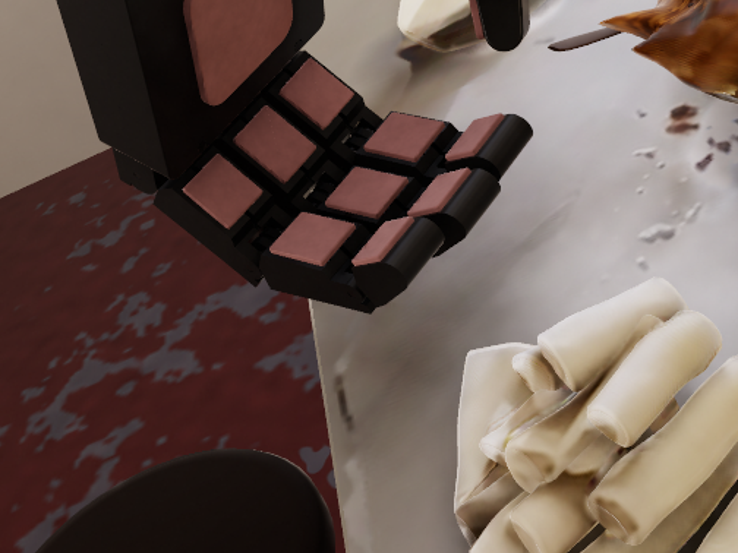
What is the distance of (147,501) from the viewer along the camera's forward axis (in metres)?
1.118

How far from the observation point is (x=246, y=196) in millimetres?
553

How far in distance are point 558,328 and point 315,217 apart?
5.88 inches

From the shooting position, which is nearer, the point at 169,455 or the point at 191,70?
the point at 191,70

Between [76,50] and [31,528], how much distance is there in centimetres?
171.7

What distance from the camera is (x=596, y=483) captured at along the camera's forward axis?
0.403 meters

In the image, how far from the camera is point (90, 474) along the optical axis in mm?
2139

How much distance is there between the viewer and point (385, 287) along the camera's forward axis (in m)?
0.503

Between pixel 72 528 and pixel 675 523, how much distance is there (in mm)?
815

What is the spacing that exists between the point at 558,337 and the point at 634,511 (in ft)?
0.211

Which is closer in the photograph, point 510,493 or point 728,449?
point 728,449

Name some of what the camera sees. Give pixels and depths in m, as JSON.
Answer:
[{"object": "roll", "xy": [577, 337], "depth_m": 0.423}]

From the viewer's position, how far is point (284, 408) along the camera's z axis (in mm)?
2060

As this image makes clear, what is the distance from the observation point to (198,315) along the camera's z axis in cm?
240.1

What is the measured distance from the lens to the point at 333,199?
21.81 inches

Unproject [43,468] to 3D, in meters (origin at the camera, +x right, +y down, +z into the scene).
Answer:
(-0.536, 0.317, 2.211)

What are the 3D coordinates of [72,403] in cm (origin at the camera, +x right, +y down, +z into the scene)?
(-51.8, 22.1, 234.0)

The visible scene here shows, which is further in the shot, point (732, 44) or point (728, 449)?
point (732, 44)
